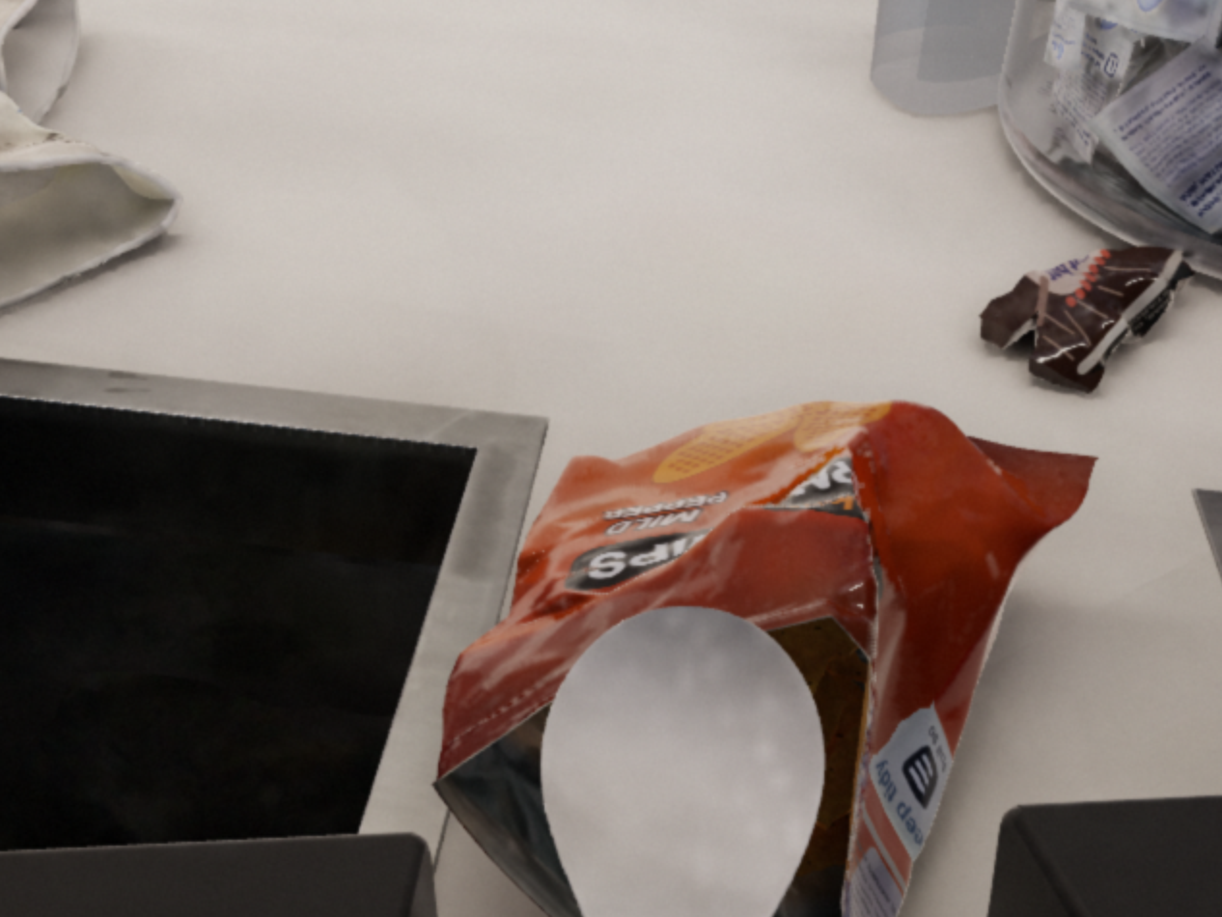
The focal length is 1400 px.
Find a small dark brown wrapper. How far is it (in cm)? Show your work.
Location: (1091, 304)
Endpoints: (1054, 268), (1133, 342)
Size in the image = √((1133 − 1054)² + (342 − 268)²) = 108 px
Real size ≈ 3.4 cm
Distance from the camera = focal length × real size ÷ size in the image = 1400 × 3.4 ÷ 108 = 44.1 cm
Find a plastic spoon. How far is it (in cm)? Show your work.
Location: (701, 777)
Endpoints: (550, 833), (812, 833)
Size in the image = 812 − 550 = 262 px
Real size ≈ 3.3 cm
Distance from the camera = focal length × real size ÷ size in the image = 1400 × 3.3 ÷ 262 = 17.6 cm
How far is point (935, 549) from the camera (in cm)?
29.2
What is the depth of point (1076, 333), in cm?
42.4
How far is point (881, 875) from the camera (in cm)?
26.7
